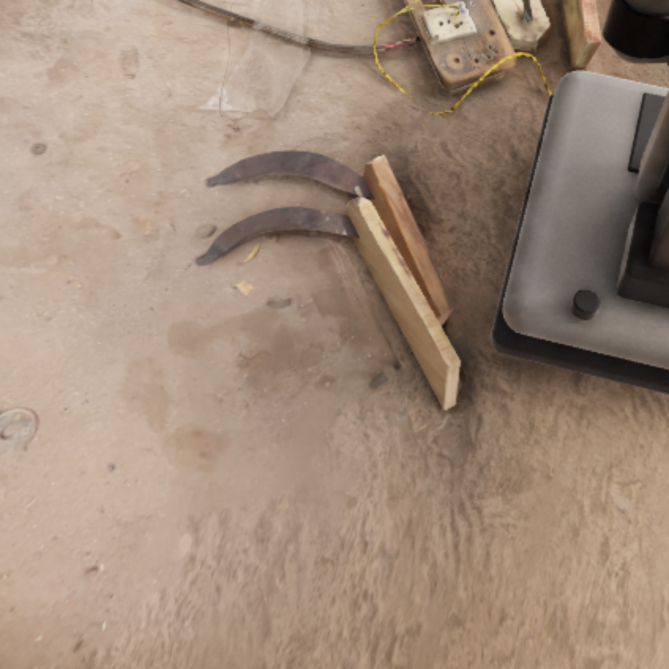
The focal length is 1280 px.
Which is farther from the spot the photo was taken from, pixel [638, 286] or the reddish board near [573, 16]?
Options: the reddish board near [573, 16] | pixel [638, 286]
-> the reddish board near [573, 16]
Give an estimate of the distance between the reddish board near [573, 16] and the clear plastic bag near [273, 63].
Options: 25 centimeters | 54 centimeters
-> 54 centimeters
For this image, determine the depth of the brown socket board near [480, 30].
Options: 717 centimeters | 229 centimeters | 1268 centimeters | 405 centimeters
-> 229 centimeters
